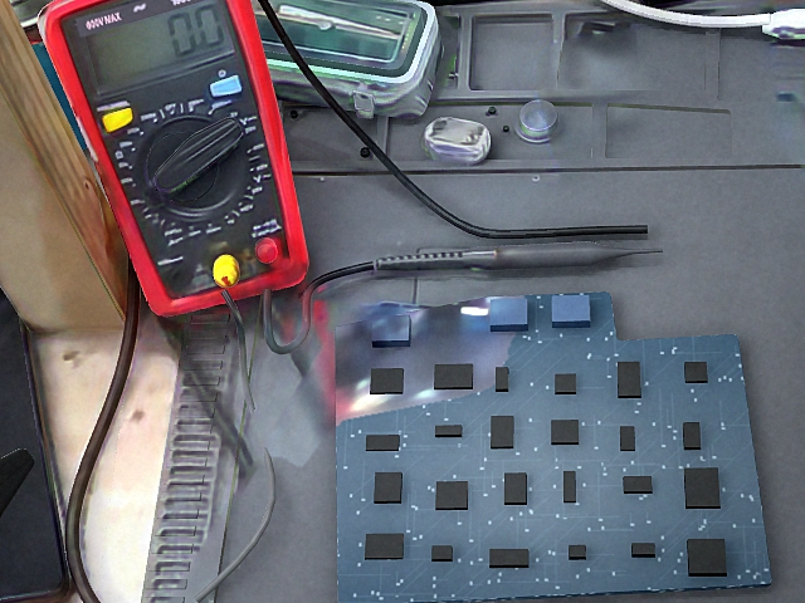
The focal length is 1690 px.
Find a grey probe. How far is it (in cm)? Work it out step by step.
Location: (536, 260)
Endpoints: (376, 264), (662, 249)
Apparent size = √((662 - 376)² + (264 - 249)²) = 286 px
Physical size ≈ 11.4 cm
Distance = focal length · physical size / apparent size = 1690 · 11.4 / 286 = 67.4 cm
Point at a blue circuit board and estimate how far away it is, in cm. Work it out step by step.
Location: (605, 481)
Endpoints: (336, 457), (751, 435)
Apparent size = √((751 - 336)² + (457 - 435)²) = 416 px
Physical size ≈ 15.5 cm
Distance = focal length · physical size / apparent size = 1690 · 15.5 / 416 = 63.0 cm
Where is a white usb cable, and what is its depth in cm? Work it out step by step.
Location: (691, 20)
Endpoints: (620, 9), (769, 24)
Apparent size = √((769 - 620)² + (24 - 9)²) = 150 px
Physical size ≈ 6.3 cm
Distance = focal length · physical size / apparent size = 1690 · 6.3 / 150 = 71.0 cm
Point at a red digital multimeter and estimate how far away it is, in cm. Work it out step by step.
Location: (159, 165)
Endpoints: (94, 163), (280, 115)
Apparent size = √((280 - 94)² + (163 - 115)²) = 192 px
Physical size ≈ 7.3 cm
Distance = focal length · physical size / apparent size = 1690 · 7.3 / 192 = 64.3 cm
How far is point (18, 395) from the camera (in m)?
0.670
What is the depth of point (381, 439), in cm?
64.0
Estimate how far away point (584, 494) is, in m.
0.621
